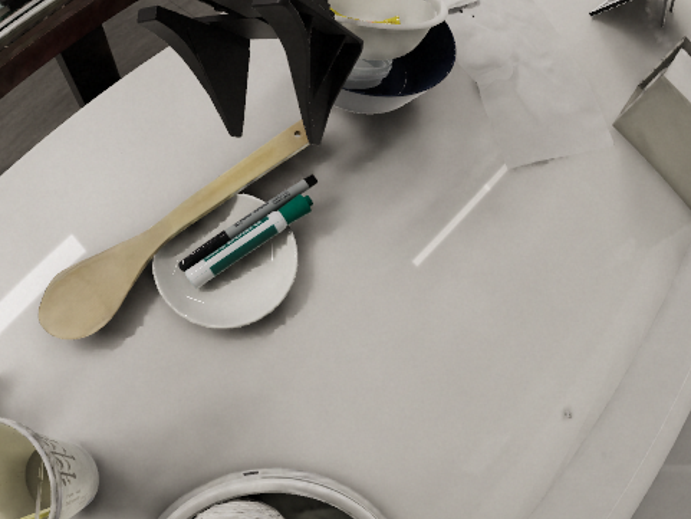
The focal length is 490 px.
Q1. Can you tell how far pixel <444, 394> is from the camera? (Unit: centimetres)
A1. The camera sees pixel <444, 394> at a depth of 40.5 centimetres.

Q2. What depth would a depth sensor at the camera report for the wooden spoon near <65, 304>? (Unit: centimetres)
A2. As far as I can tell, the wooden spoon near <65, 304> is 35.2 centimetres from the camera.

Q3. Report the depth value at the napkin holder near <657, 134>. (Unit: centimetres)
A3. In camera coordinates, the napkin holder near <657, 134> has a depth of 51.1 centimetres.

Q4. Camera distance of pixel <407, 335>? (Unit: centimetres)
A4. Pixel <407, 335> has a depth from the camera of 41.8 centimetres.

Q5. quick q: pixel <688, 306> under 70 centimetres from the cam?
A5. yes

Q6. How far is pixel <515, 101> from me, looking through this camera? (Unit: centimetres)
A6. Pixel <515, 101> lies at roughly 53.5 centimetres from the camera.

Q7. Which object has the greater depth, pixel <535, 255> or pixel <82, 294>?
A7. From the camera's viewpoint, the farther of pixel <535, 255> and pixel <82, 294> is pixel <535, 255>.

Q8. what is distance of pixel <391, 289> to the camera
(Unit: centimetres)
A8. Measured from the camera, pixel <391, 289> is 43.0 centimetres away.

